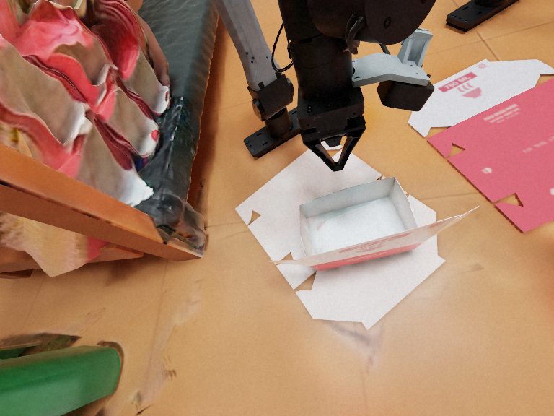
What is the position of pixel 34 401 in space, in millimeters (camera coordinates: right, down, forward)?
(-347, 276, 309)

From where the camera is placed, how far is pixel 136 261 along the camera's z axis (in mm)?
536

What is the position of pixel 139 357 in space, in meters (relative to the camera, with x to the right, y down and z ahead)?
(-0.276, 0.301, 0.435)

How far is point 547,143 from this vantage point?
1.278 feet

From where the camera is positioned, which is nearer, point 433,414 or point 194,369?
point 433,414

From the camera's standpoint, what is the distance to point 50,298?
0.563 meters

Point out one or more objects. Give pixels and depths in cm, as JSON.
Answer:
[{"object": "open box", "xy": [358, 221], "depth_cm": 42.1}]

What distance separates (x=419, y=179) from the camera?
0.431 metres

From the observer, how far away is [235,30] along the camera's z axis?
13.85 inches

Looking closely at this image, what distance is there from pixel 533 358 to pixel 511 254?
0.141m

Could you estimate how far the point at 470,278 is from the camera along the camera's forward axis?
1.130 ft

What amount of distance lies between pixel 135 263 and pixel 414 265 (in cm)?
60.8

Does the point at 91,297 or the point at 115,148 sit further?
the point at 91,297

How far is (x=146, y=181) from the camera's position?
15.99 inches

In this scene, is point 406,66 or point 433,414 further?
point 433,414

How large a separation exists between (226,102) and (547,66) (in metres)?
0.772

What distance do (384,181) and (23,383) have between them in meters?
0.633

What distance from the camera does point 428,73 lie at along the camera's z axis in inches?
20.95
